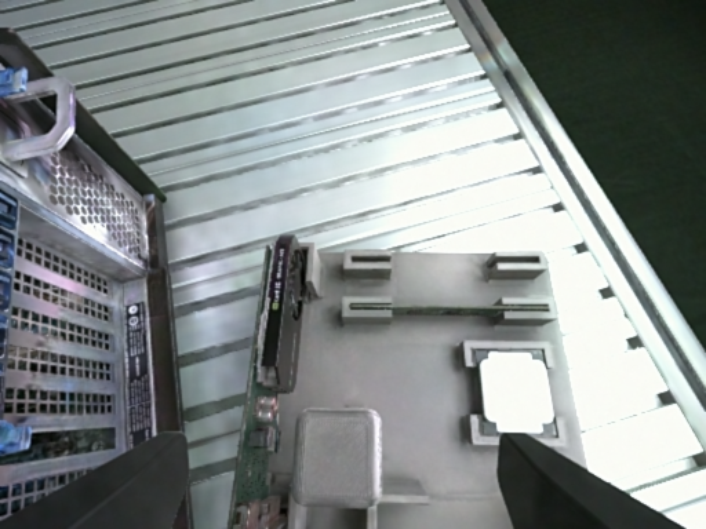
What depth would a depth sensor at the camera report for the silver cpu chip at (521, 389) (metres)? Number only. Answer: 0.240
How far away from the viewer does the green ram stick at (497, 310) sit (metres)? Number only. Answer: 0.253
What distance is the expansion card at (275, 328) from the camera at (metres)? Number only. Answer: 0.199
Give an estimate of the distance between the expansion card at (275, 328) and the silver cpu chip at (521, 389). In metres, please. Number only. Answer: 0.165
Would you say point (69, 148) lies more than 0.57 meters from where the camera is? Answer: no
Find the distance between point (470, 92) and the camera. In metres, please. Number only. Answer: 0.366
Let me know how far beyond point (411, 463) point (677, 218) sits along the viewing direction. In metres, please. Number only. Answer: 0.971
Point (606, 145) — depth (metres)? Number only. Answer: 1.330
